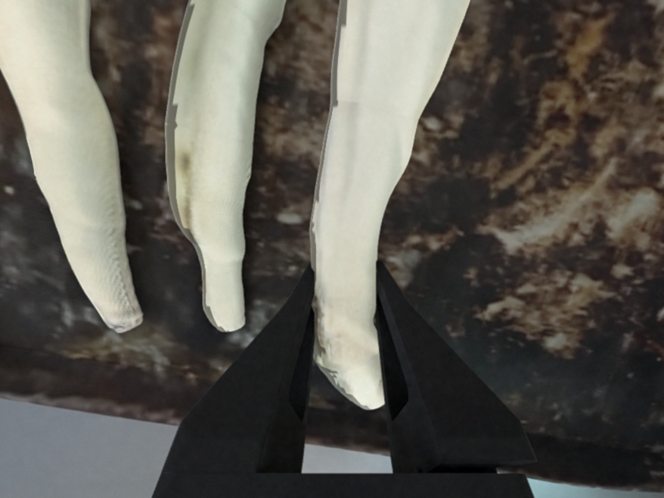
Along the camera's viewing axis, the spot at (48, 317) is 17.7cm out.
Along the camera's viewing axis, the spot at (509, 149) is 14.3cm out.
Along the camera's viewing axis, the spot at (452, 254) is 16.2cm out.
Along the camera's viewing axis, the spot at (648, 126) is 13.6cm out.
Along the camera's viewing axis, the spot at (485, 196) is 15.2cm out.
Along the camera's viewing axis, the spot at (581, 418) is 18.7cm out.
